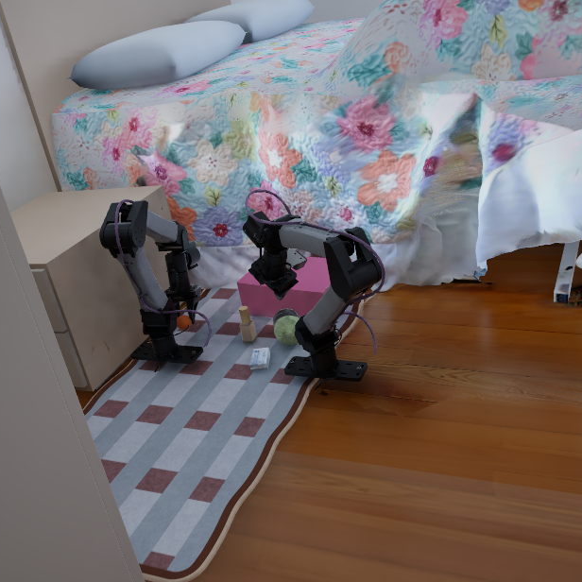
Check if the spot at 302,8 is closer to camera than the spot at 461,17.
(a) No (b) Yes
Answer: a
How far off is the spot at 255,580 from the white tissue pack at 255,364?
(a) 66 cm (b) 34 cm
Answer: a
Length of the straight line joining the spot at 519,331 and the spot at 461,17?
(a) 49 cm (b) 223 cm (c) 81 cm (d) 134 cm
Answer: c
